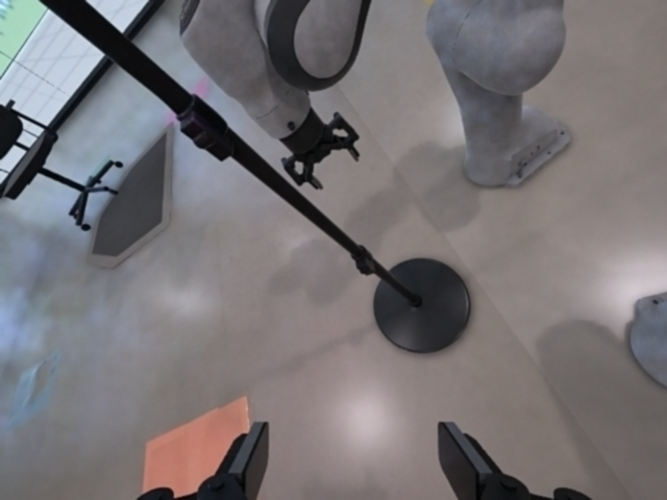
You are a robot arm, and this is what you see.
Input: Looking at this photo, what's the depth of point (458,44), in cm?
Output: around 44.0 cm
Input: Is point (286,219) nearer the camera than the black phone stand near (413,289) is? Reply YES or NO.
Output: NO
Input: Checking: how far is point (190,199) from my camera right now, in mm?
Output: around 1511 mm
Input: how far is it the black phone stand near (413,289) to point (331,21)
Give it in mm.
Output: around 557 mm
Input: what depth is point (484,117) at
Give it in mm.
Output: around 534 mm
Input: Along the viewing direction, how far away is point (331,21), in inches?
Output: around 10.3 in
